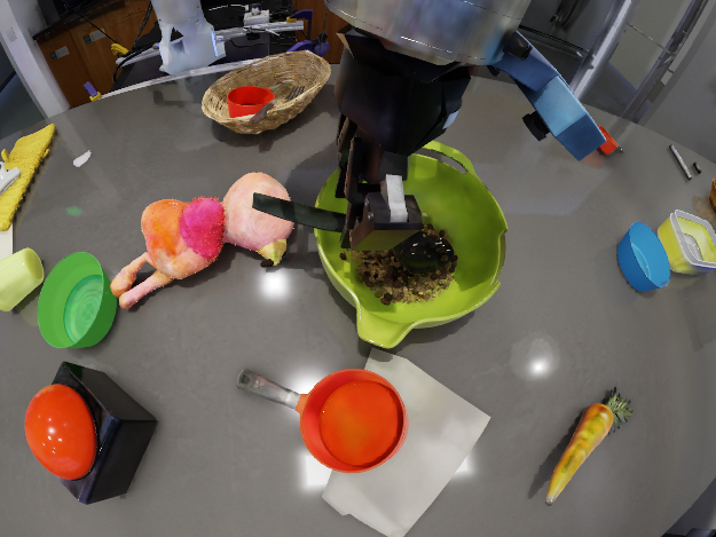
Input: Checking: how far is the dark spoon seen at (309, 212) from my camera right now (cm)? Roughly is fine. Use a full sentence.
Output: The dark spoon seen at (309, 212) appears at a camera distance of 26 cm.
Input: depth from camera for the orange-red measuring cup seen at (347, 429)
(Unit: cm) Roughly is fine. Use a full sentence.
Output: From the viewpoint of this photo, the orange-red measuring cup seen at (347, 429) is 27 cm away.
Input: Work out how far the spot at pixel (30, 411) is from the camera's viewpoint. (Unit: cm) Roughly is fine. Use a full sentence.
Output: The spot at pixel (30, 411) lies at roughly 14 cm from the camera.
Input: So how far away from us is the black box seen at (79, 436) in this picture (cm)? Roughly is fine. Use a full sentence.
Output: The distance between the lens and the black box seen at (79, 436) is 15 cm.
Input: Distance, the dark spoon seen at (309, 212) to the green mixing bowl seen at (482, 250) (cm)? Roughly is fine. Use a full sentence.
Output: The segment joining the dark spoon seen at (309, 212) and the green mixing bowl seen at (482, 250) has a length of 19 cm.
Input: Can you tell if the spot at pixel (360, 34) is closer to the camera than the green mixing bowl seen at (482, 250)?
Output: Yes.
Input: Which is closest to the camera between the spot at pixel (407, 389) and the spot at pixel (102, 431)? Use a full sentence.
Output: When the spot at pixel (407, 389) and the spot at pixel (102, 431) are compared by distance to the camera, the closer is the spot at pixel (102, 431).
Input: Checking: how far is the spot at pixel (8, 299) from my camera right now (cm)? Roughly is fine. Use a full sentence.
Output: Looking through the camera, the spot at pixel (8, 299) is about 24 cm away.
